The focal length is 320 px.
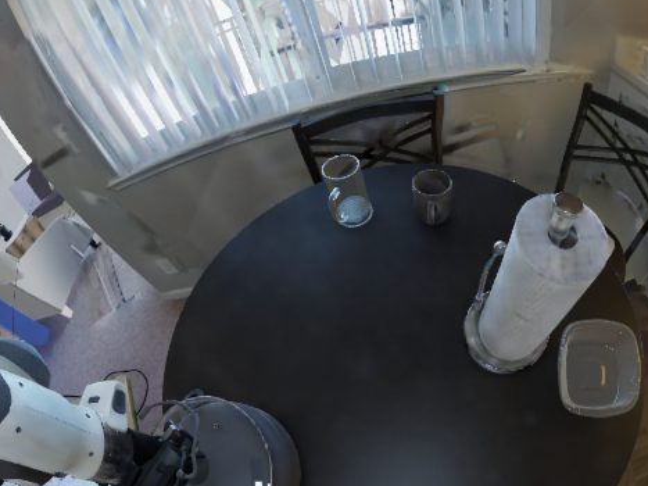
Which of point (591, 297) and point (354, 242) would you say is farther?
point (354, 242)

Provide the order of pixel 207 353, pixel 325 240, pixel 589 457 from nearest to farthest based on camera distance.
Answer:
pixel 589 457, pixel 207 353, pixel 325 240

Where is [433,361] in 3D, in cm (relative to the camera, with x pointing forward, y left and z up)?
(52.1, -19.4, -21.5)

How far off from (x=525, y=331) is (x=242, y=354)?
1.764ft

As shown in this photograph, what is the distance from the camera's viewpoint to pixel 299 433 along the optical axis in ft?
1.648

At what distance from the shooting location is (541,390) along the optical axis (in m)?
0.418

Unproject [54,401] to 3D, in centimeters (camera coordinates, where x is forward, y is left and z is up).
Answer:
(19.9, 25.8, -15.2)

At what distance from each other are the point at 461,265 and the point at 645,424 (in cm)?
125.8

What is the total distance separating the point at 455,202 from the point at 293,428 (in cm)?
62.4

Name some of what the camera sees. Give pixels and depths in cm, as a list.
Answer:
- silver paper towel holder (493, 363): 47.2 cm
- white paper towel roll (515, 303): 34.2 cm
- chair (304, 143): 93.8 cm
- clear plastic food container (591, 390): 37.5 cm
- clear glass mug (346, 195): 69.5 cm

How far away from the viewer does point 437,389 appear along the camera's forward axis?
0.487 meters

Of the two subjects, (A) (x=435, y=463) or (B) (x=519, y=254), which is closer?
(B) (x=519, y=254)

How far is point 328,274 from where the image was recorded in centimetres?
70.8

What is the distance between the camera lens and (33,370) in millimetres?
246

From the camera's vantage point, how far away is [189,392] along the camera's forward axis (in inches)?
23.84

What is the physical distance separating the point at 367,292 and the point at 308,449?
33.5 centimetres

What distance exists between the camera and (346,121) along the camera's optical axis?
0.962 m

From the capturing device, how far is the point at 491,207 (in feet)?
2.268
